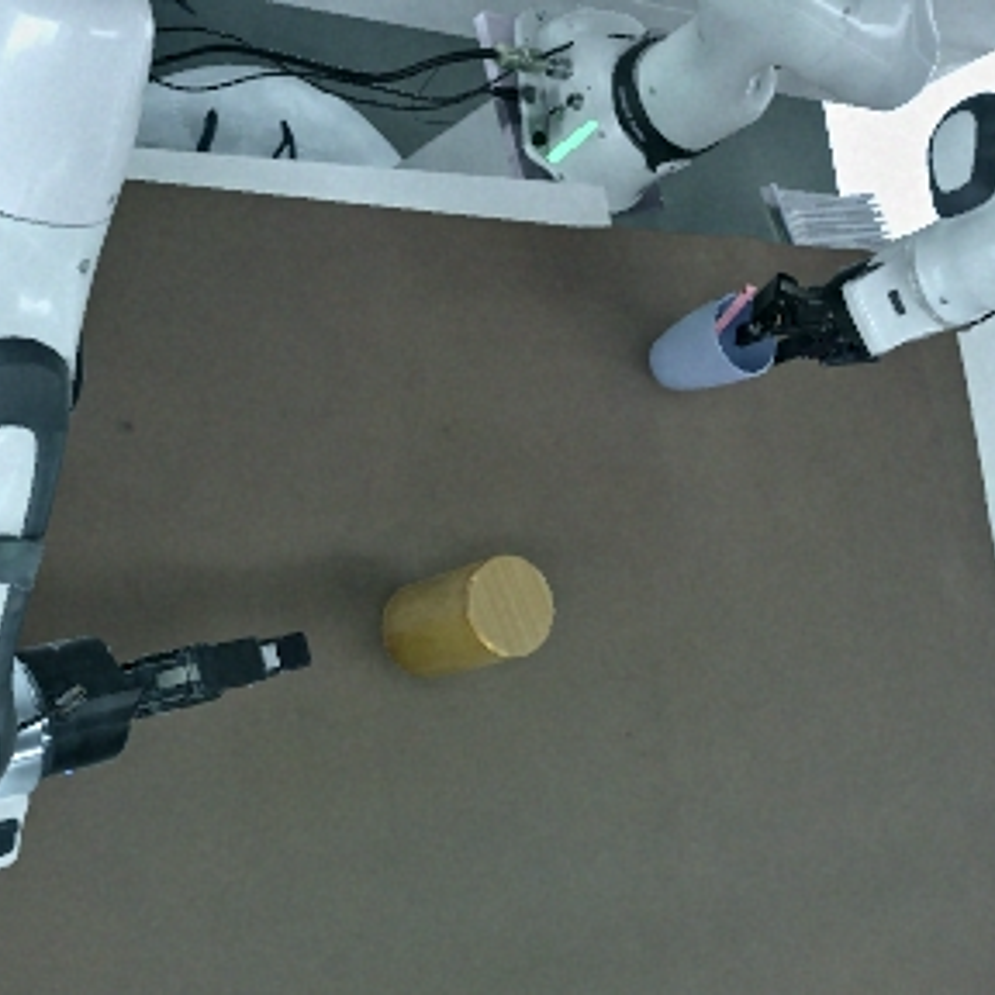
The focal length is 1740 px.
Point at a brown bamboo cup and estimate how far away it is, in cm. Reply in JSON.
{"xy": [509, 620], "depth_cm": 134.3}
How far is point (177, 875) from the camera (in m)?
1.27
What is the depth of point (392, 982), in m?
1.36
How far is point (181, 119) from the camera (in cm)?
223.4
